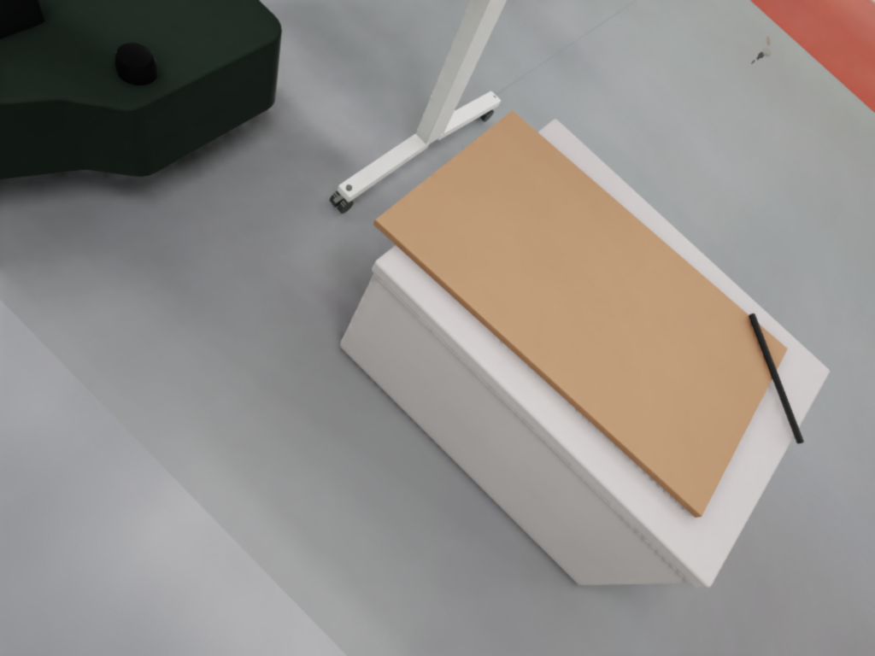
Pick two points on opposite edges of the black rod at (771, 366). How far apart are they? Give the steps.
Physical size ~ 25.8 cm
Edge pixels: (751, 313), (800, 443)
Apparent size = sqrt((800 - 751)**2 + (443 - 313)**2) = 139 px
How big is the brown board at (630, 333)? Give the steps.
Physical size ~ 73.2 cm
Edge pixels: (444, 164), (743, 435)
Apparent size = sqrt((743 - 444)**2 + (435 - 164)**2) = 404 px
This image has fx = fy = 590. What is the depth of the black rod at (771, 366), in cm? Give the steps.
Distance = focal length * physical size / apparent size = 590 * 25.8 / 139 = 109.5 cm
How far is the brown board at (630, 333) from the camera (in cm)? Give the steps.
Distance = focal length * physical size / apparent size = 590 * 73.2 / 404 = 106.9 cm
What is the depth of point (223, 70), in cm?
113.0
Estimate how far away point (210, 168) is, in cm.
139.4
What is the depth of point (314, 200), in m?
1.451
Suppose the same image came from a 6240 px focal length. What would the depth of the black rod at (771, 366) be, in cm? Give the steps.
Distance = focal length * physical size / apparent size = 6240 * 25.8 / 139 = 1158.2 cm
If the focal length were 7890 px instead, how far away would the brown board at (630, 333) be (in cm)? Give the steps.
Distance = focal length * physical size / apparent size = 7890 * 73.2 / 404 = 1429.6 cm
